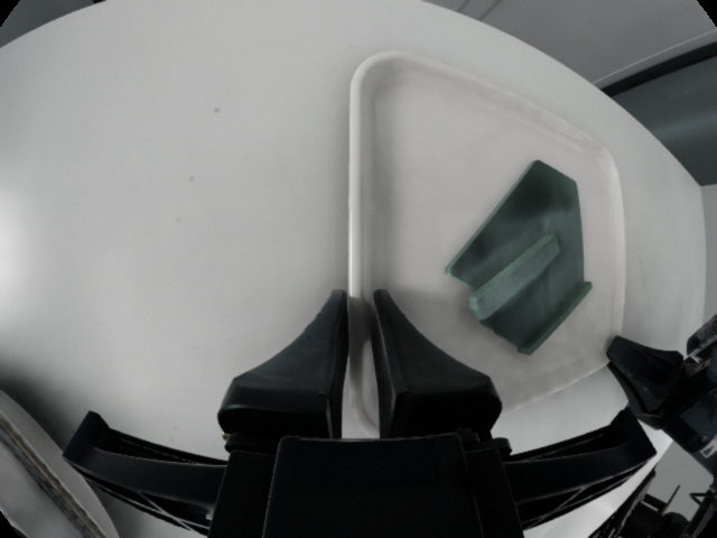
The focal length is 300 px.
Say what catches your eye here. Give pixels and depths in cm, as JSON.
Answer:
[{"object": "dark green scoop", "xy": [512, 276], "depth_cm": 13.5}]

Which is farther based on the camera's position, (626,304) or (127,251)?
(626,304)

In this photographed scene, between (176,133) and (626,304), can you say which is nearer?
(176,133)

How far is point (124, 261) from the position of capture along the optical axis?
111 mm

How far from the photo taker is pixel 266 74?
12.6 cm

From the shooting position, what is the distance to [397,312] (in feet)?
0.322

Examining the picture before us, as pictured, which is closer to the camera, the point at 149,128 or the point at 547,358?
the point at 149,128

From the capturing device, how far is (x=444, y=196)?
13.8 cm

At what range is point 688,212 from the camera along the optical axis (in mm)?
313

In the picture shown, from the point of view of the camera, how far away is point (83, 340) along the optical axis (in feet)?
0.340

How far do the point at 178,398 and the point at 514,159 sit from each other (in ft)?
0.745

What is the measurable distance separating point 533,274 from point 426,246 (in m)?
0.064

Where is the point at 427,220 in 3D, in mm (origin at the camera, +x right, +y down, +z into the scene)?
(32, -23, 135)

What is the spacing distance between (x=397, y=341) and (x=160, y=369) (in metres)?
0.115

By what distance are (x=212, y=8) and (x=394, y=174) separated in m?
0.155

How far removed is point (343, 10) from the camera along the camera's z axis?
136mm

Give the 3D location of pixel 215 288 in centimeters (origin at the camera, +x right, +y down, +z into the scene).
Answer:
(-6.4, 0.9, 12.4)

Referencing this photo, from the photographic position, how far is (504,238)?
0.145 metres
